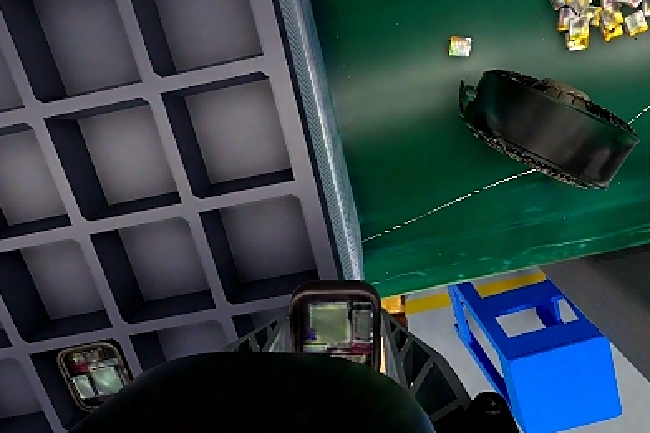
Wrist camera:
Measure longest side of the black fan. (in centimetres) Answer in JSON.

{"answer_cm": 14}

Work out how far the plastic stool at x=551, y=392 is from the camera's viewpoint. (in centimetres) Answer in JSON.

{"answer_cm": 82}

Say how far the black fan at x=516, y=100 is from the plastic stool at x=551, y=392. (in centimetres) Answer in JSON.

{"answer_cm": 82}

